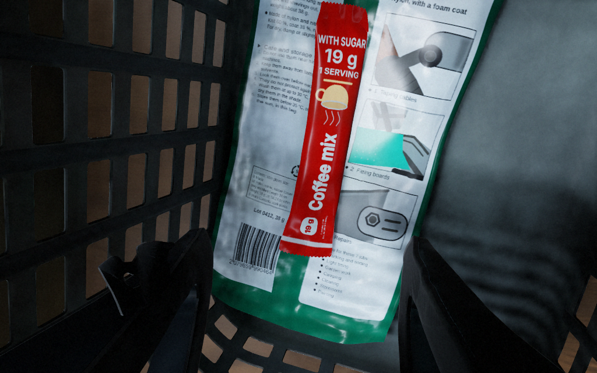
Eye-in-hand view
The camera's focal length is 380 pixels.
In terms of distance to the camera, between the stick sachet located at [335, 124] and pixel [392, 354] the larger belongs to pixel [392, 354].
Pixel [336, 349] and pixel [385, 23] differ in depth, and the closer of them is pixel [385, 23].
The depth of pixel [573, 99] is 218 mm.
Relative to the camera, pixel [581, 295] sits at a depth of 218 mm.
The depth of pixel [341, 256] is 257 mm.
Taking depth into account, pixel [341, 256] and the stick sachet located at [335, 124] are 88 mm apart.
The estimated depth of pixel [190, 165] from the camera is 312 mm.
